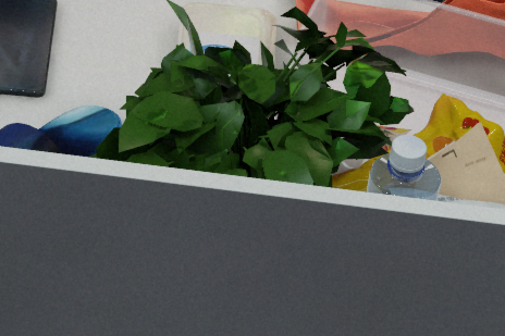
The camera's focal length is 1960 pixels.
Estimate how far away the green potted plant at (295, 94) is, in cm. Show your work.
Real size ≈ 23.2 cm
Opposite edges: (148, 76), (413, 109)
Size in the image = √((413 − 148)² + (109 − 76)²) = 267 px
Depth = focal length × real size / size in the image = 1960 × 23.2 / 267 = 170.3 cm
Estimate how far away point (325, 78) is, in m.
1.734
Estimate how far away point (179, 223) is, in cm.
142.6
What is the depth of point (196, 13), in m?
2.047
